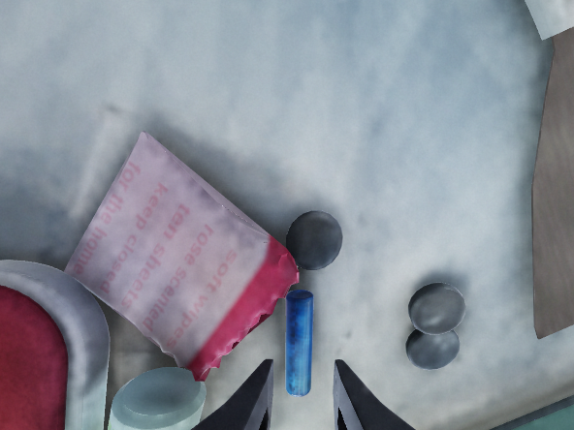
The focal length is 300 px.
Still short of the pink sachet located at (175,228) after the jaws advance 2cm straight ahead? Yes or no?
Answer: no
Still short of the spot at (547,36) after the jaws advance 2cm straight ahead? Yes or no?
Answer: no
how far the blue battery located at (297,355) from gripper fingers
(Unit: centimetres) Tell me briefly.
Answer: About 0.7cm from the blue battery located at (297,355).
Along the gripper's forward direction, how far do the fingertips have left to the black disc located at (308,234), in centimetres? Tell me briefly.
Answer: 1.2cm from the fingertips.
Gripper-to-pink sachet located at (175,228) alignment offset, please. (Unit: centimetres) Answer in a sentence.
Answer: That's 4.2cm to the left and 5.2cm up.
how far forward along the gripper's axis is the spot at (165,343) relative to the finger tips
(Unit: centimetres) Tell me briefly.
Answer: Approximately 0.6cm.
